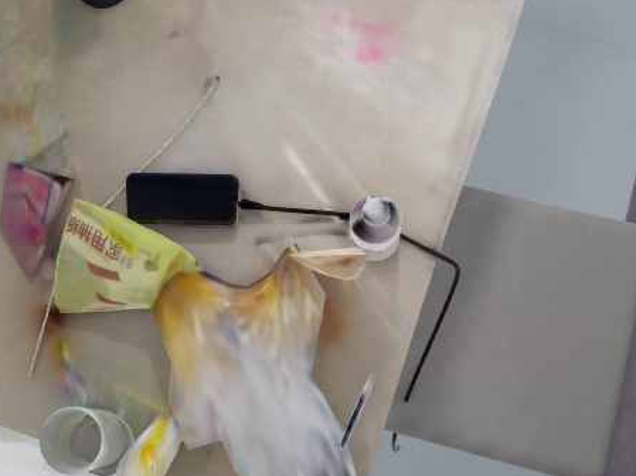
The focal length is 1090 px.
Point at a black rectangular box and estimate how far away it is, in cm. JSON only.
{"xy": [203, 207], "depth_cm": 158.5}
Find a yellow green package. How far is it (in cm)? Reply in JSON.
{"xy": [109, 268], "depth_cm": 154.8}
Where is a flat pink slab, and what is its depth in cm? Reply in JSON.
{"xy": [33, 191], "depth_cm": 165.1}
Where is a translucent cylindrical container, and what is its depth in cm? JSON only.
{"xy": [60, 438], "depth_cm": 151.8}
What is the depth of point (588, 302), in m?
1.785
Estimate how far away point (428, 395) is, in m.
1.800
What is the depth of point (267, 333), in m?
1.476
